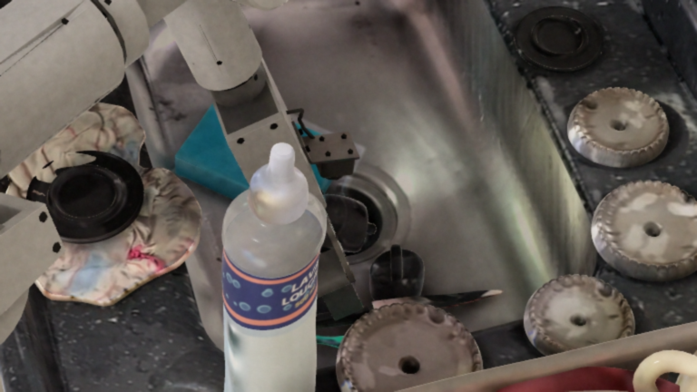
**Report the depth value at the small black disc near x=554, y=45. (in m)**
Roughly 1.33 metres.

**Report the depth value at the surface at x=543, y=127. (in m)**
Roughly 1.30 metres.

**Report the depth value at the surface at x=300, y=95. (in m)**
Roughly 1.48 metres.

**Report the depth value at the surface at x=387, y=171. (in m)**
Roughly 1.43 metres.

**Report the depth value at the surface at x=31, y=174. (in m)**
Roughly 1.23 metres.

**Report the depth value at the surface at x=119, y=208. (in m)**
Roughly 1.22 metres.

